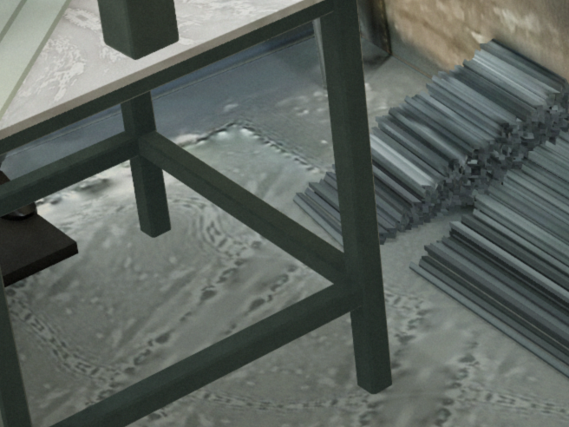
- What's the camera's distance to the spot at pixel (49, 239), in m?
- 4.11 meters, roughly.
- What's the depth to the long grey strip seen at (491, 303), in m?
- Maybe 3.82 meters.
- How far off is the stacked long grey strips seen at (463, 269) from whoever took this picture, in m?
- That's 3.89 meters.
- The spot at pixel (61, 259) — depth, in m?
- Roughly 4.08 meters from the viewpoint.
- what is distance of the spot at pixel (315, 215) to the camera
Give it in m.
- Roughly 4.11 meters.
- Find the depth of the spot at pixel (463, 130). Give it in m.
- 4.11 meters from the camera.
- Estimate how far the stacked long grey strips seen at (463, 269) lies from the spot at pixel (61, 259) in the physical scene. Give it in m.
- My estimate is 0.75 meters.
